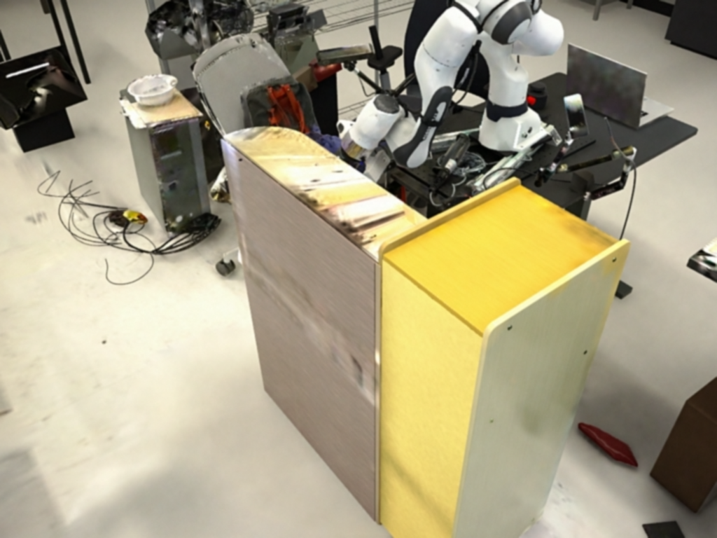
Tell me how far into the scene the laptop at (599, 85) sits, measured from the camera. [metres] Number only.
2.20
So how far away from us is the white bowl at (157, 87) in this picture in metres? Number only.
2.83
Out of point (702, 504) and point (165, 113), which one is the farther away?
point (165, 113)
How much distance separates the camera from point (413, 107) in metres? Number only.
2.70
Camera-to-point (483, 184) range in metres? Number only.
1.83
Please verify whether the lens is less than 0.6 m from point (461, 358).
No.
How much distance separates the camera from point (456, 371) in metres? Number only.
1.18
